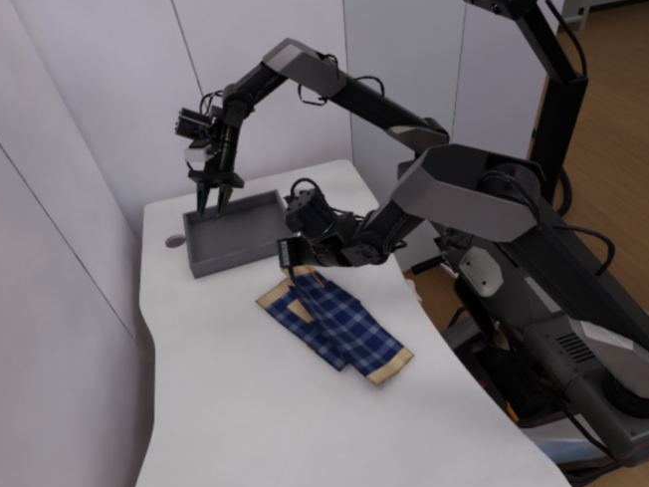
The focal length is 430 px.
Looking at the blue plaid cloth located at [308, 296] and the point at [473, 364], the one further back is the point at [473, 364].
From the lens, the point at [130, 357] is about 0.868 m away.
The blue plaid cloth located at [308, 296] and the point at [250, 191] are 0.488 m apart.
